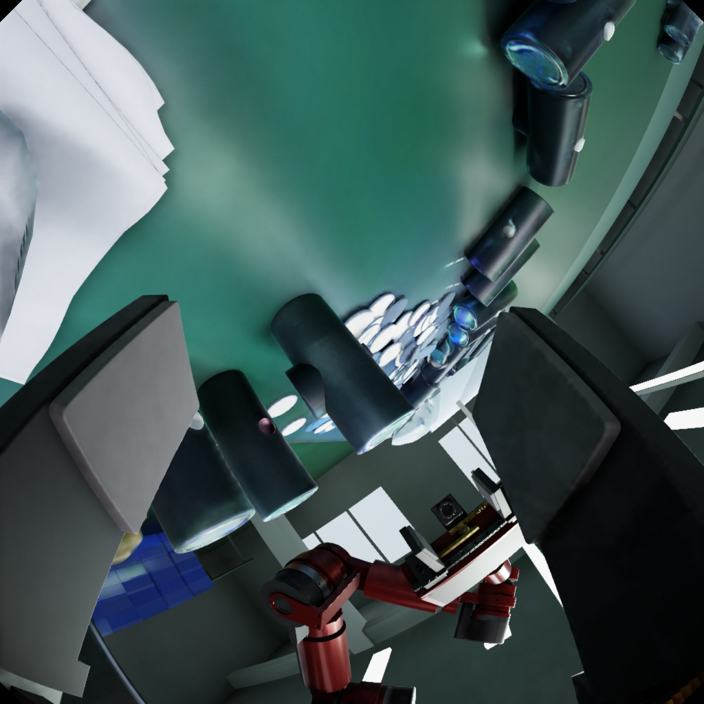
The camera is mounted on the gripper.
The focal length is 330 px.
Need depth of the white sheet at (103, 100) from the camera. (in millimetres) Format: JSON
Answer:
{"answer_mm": 61}
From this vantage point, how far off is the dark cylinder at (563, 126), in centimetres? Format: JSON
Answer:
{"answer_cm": 16.2}
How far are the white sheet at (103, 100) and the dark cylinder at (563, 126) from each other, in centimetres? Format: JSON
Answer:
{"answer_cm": 26.0}
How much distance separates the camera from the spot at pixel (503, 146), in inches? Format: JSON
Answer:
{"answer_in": 8.9}
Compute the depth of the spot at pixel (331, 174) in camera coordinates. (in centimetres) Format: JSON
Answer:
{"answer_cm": 16.0}
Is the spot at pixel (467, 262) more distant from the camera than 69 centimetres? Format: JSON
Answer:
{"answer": false}
